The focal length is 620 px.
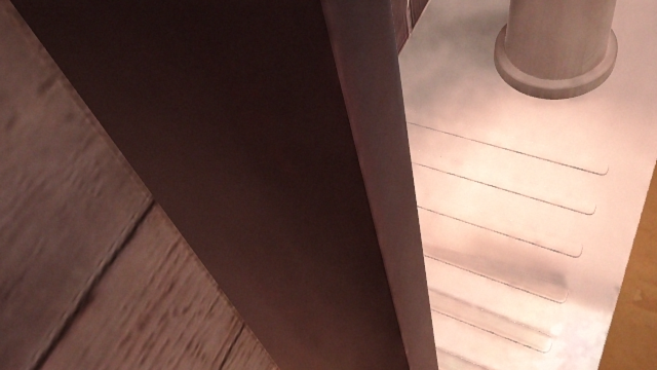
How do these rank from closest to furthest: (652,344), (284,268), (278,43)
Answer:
(278,43) < (284,268) < (652,344)

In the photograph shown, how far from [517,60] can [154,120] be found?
20.4 cm

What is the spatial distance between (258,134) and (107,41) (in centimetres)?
2.0

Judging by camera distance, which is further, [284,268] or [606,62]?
[606,62]

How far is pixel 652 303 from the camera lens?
0.302 meters

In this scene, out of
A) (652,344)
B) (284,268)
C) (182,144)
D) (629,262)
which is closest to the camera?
(182,144)

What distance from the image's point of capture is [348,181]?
2.77 inches

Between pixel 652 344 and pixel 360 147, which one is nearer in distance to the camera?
pixel 360 147

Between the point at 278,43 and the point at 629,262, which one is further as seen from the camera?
the point at 629,262

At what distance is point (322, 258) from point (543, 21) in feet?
0.569

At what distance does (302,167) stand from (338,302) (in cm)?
4.2

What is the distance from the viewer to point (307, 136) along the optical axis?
66 mm

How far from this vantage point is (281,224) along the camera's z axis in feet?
0.296

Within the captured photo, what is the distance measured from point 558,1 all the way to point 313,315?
0.521 feet

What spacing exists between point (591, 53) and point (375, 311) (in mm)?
183

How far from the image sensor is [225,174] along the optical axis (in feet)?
0.278

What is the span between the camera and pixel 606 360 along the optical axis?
0.294 meters

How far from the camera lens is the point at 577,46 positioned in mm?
236

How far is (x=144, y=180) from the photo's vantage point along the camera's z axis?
10.3 cm

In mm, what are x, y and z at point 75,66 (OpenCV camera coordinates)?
(-32, -15, 79)

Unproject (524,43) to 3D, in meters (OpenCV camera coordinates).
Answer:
(0.077, -0.055, 0.245)

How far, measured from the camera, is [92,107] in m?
0.088

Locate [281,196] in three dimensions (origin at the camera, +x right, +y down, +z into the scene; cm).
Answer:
(-0.6, 0.2, 8.2)
